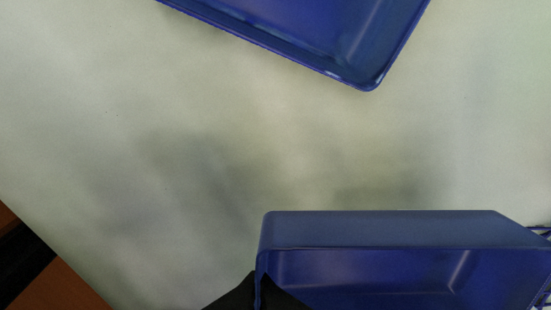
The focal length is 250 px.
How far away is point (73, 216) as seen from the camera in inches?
8.05

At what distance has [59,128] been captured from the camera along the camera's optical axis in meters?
0.174

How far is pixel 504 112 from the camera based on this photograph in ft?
0.629

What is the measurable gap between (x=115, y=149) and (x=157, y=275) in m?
0.137

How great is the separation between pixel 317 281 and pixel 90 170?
0.193m

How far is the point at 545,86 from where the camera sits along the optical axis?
0.186 meters

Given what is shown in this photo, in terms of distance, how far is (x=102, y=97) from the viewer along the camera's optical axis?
0.168 meters

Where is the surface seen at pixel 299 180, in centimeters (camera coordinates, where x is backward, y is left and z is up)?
(-20.4, -1.9, -2.1)

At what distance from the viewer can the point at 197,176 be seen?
19.7 cm

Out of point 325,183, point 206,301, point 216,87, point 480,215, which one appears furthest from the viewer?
point 206,301

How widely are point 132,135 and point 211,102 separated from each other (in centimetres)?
6.7

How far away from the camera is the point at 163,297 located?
0.251m

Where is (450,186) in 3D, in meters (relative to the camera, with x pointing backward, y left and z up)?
(-0.214, -0.144, -0.026)

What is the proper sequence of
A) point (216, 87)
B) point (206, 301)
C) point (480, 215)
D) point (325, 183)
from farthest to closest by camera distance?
point (206, 301)
point (325, 183)
point (216, 87)
point (480, 215)

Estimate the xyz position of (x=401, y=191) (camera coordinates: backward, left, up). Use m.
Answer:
(-0.214, -0.105, -0.032)

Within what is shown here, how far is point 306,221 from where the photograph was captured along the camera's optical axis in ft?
0.419

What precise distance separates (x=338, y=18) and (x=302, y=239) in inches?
5.23

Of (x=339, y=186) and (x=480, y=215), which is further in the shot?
(x=339, y=186)

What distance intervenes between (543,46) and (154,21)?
250 mm

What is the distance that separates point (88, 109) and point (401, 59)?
0.721ft

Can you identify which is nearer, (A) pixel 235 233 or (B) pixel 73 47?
(B) pixel 73 47

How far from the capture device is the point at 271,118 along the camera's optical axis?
0.182m

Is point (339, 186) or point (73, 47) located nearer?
point (73, 47)
